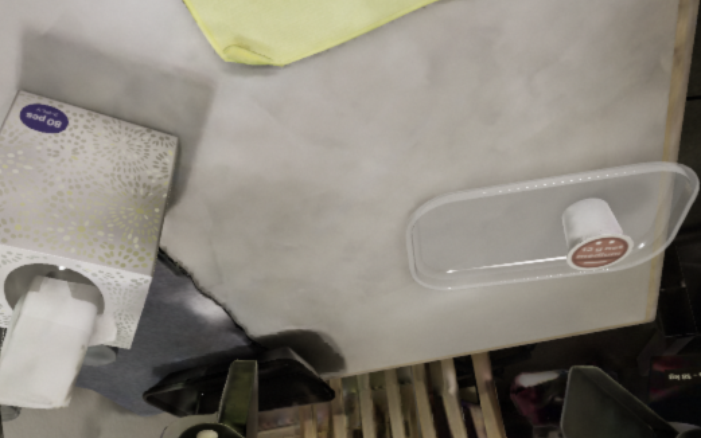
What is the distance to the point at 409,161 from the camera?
448mm

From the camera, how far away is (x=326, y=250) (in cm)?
53.1

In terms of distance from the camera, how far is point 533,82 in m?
0.399

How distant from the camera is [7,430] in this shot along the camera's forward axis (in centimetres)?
74.0

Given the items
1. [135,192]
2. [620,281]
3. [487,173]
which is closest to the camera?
[135,192]

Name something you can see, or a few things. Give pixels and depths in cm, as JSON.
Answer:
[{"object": "white tissue", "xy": [58, 337], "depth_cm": 32.4}, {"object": "white cup", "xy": [596, 242], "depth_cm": 46.2}, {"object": "clear plastic tray", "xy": [471, 227], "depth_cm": 51.4}, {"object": "tissue box", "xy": [61, 200], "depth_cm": 33.2}]

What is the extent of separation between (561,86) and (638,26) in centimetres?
5.3

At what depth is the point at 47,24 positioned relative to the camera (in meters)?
0.339

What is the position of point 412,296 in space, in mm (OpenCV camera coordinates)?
(65, 89, 602)

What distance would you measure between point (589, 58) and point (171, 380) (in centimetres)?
58.6

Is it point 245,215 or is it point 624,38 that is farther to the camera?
point 245,215

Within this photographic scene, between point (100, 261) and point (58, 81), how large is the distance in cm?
13.8

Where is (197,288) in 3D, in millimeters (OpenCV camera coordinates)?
(-167, 77, 566)

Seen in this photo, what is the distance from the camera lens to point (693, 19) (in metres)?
0.373

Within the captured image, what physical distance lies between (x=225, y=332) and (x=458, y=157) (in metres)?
0.351

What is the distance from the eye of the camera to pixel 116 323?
37.0 centimetres

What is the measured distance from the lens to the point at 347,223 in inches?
19.75

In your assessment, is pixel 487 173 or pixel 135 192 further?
pixel 487 173
